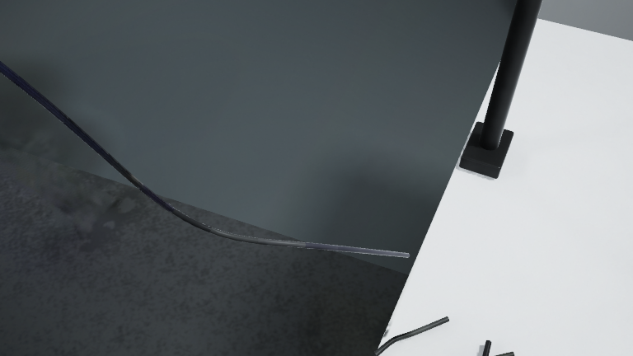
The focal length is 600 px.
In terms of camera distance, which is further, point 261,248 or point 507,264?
point 261,248

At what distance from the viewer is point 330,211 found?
184.2 cm

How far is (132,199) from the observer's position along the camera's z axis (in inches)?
73.96

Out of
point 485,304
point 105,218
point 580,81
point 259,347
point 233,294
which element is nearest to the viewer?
point 485,304

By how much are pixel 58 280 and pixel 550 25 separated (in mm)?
1408

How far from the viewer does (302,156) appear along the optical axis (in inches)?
78.85

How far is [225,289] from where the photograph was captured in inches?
65.16

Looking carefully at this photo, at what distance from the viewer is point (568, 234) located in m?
0.830

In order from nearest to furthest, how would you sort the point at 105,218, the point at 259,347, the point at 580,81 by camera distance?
the point at 580,81
the point at 259,347
the point at 105,218

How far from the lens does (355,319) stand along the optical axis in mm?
1592

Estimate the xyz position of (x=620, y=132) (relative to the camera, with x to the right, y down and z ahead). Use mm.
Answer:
(488, -73, 966)

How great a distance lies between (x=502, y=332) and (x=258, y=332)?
0.942 meters

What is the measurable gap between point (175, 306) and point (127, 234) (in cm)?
30.3

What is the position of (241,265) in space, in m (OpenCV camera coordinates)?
(-0.212, 0.249, 1.708)

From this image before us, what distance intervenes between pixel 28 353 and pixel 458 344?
1.239m

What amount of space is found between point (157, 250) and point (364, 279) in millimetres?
606

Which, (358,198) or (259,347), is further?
(358,198)

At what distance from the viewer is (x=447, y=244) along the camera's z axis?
32.21 inches

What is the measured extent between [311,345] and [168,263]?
483 millimetres

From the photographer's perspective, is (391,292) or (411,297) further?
(391,292)

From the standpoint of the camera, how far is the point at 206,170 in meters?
1.959

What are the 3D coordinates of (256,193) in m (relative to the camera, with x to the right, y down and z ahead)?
(-0.188, 0.048, 1.893)

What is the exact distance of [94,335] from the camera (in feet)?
5.127
